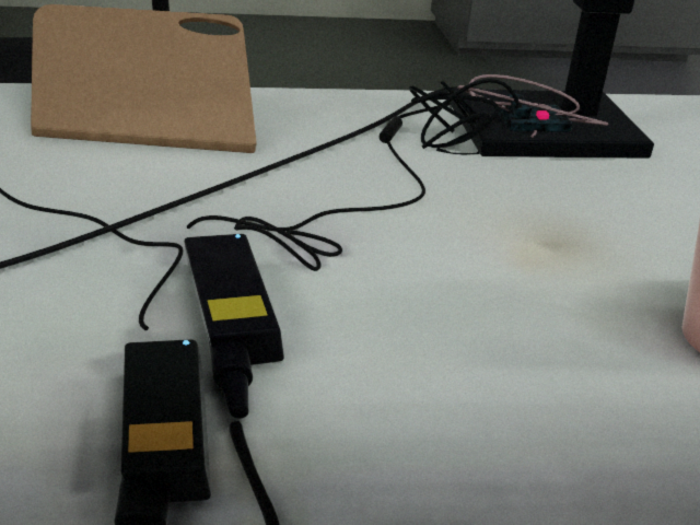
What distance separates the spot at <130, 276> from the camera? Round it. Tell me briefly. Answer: 25 inches from the camera.
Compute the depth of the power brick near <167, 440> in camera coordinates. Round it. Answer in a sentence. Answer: It's about 18 inches away.
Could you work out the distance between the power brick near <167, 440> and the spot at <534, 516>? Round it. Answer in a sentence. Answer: I get 7 inches.
